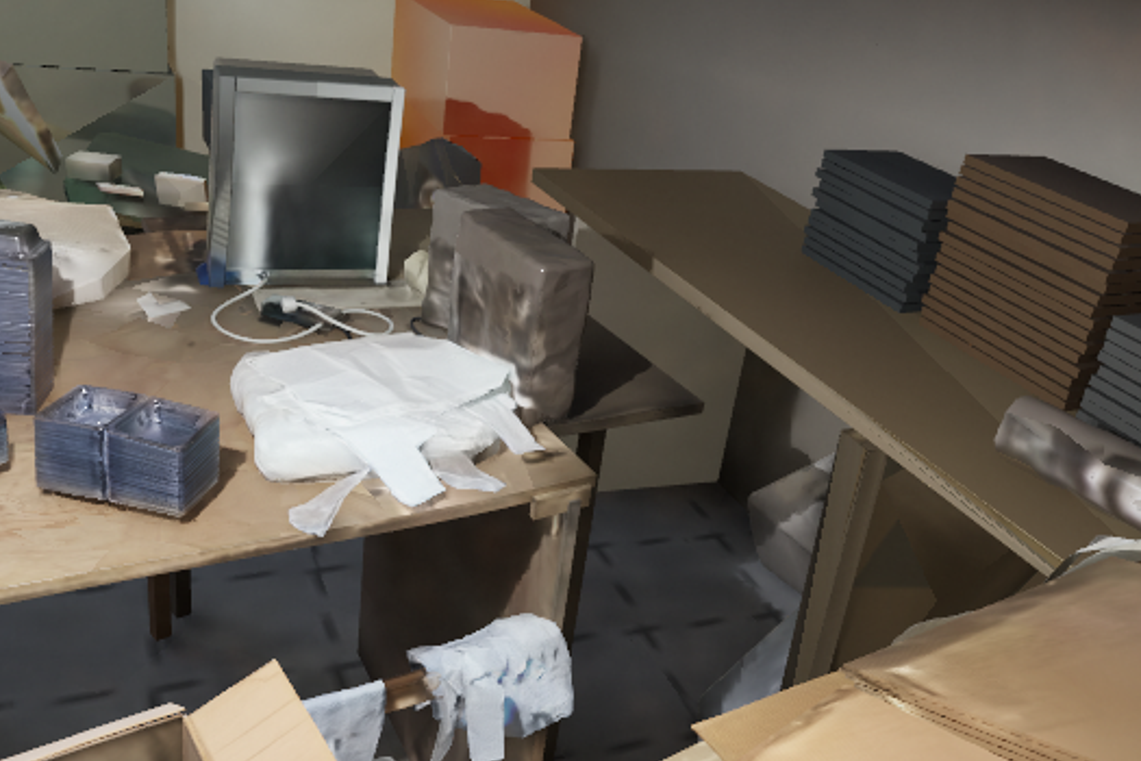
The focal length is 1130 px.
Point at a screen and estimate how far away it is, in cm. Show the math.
Pixel: (329, 211)
Edges: (300, 284), (310, 65)
Span in pixels = √((310 - 300)² + (284 - 65)²) = 219 px
Real span ≈ 44.3 cm
Distance = focal length × real span / span in pixels = 1130 × 44.3 / 219 = 228.6 cm
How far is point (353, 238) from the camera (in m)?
2.367
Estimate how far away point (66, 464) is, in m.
1.537
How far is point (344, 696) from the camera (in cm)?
173.3
